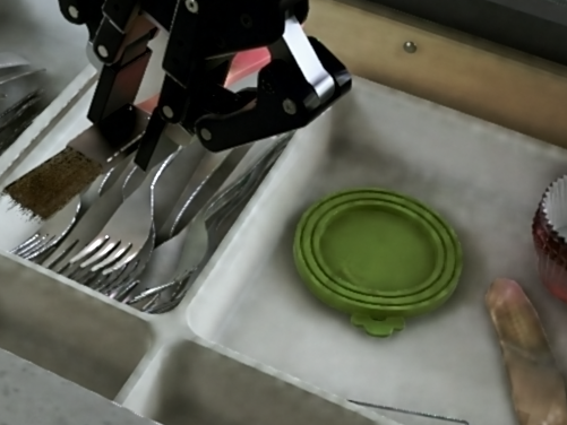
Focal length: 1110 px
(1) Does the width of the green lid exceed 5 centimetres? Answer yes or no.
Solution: yes
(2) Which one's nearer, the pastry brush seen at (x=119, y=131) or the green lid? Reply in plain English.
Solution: Looking at the pastry brush seen at (x=119, y=131) and the green lid, the camera sits closer to the pastry brush.
